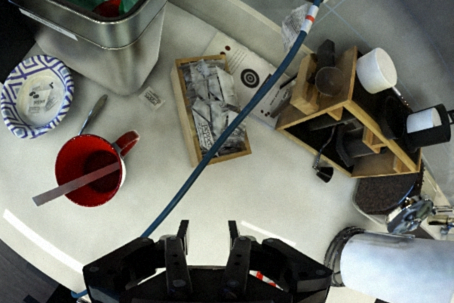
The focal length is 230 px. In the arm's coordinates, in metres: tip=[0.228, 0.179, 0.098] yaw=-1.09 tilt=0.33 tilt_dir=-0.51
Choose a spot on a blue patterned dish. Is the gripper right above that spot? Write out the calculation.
Blue patterned dish: pixel (57, 71)
Going straight down, the gripper lands at: (178, 203)
Error right in the picture ≈ -0.234 m
Error up in the picture ≈ 0.213 m
Picture right, in the arm's axes = (cos(yaw), sin(yaw)) = (cos(-1.09), sin(-1.09)) = (0.462, -0.887)
Picture up, in the arm's axes = (-sin(yaw), cos(yaw)) = (0.887, 0.462)
Move = error right × picture right + error up × picture up = -0.234 × (0.462, -0.887) + 0.213 × (0.887, 0.462) = (0.081, 0.306) m
New position = tip + move = (0.228, 0.179) + (0.081, 0.306) = (0.309, 0.485) m
Length of the move = √(0.081² + 0.306²) = 0.317 m
Lined up (within 0.02 m)? 0.317 ≥ 0.02, so no
